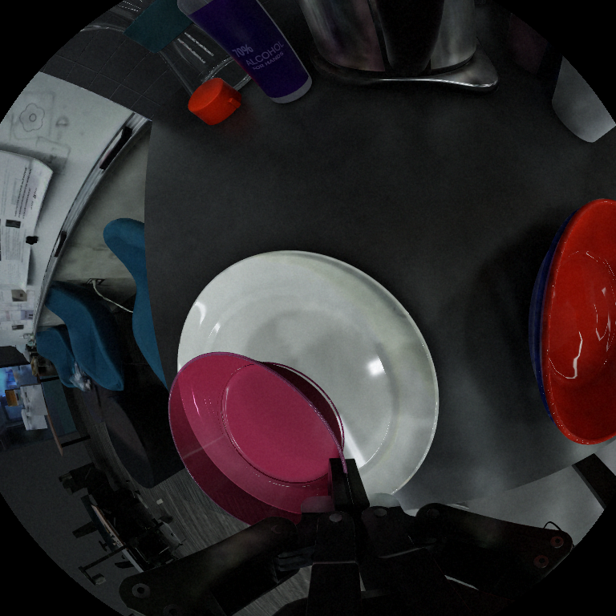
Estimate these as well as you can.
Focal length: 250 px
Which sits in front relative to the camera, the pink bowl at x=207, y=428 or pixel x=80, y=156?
The pink bowl at x=207, y=428
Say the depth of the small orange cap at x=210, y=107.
0.185 metres
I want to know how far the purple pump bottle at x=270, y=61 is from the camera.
0.124 metres
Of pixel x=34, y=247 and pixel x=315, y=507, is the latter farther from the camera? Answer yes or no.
No
